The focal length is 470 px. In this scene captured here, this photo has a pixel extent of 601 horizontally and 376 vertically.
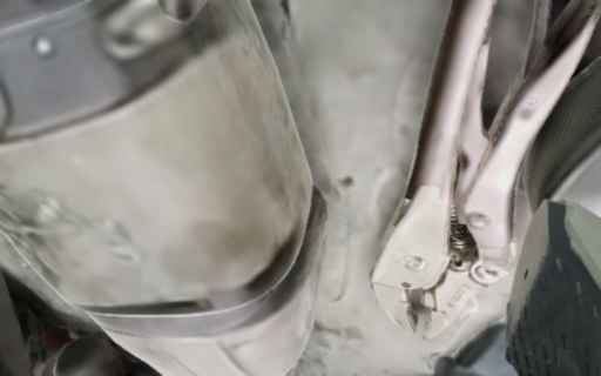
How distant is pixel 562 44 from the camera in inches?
4.49

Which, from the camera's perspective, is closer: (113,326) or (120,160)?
(120,160)

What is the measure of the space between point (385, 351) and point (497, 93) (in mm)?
151

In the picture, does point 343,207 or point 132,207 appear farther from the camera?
point 343,207

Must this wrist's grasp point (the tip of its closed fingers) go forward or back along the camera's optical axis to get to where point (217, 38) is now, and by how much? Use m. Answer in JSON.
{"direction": "forward", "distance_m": 0.029}

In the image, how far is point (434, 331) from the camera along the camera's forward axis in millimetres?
197

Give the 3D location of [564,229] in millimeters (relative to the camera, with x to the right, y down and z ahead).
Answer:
(34, 5, 61)

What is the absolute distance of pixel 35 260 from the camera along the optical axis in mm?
134

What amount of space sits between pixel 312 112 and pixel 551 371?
0.397ft

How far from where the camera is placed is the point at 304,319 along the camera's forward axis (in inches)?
6.16

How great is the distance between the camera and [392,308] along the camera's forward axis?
0.651ft

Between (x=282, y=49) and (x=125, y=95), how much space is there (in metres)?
0.071

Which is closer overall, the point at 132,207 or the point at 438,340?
the point at 132,207

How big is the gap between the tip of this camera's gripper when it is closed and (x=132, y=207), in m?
0.044

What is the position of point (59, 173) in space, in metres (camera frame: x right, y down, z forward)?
(-0.055, -0.003, 0.107)

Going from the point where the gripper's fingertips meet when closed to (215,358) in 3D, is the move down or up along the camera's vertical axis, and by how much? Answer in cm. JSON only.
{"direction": "down", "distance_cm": 5.0}

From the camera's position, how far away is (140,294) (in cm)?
13.1

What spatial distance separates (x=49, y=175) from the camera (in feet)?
0.355

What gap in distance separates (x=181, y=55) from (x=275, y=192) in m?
0.045

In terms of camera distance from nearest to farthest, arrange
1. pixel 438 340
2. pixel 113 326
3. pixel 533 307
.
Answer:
pixel 533 307 < pixel 113 326 < pixel 438 340

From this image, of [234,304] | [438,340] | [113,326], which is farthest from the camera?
[438,340]

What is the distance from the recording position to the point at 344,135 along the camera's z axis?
168 millimetres

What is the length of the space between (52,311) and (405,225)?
298 mm

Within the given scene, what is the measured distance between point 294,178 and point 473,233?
0.065 m

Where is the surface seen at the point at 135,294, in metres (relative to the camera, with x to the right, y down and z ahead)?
(-0.046, 0.030, 0.132)

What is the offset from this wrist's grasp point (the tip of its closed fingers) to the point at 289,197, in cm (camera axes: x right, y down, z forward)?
(0.4, -0.1, 5.6)

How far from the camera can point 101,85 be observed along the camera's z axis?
94 millimetres
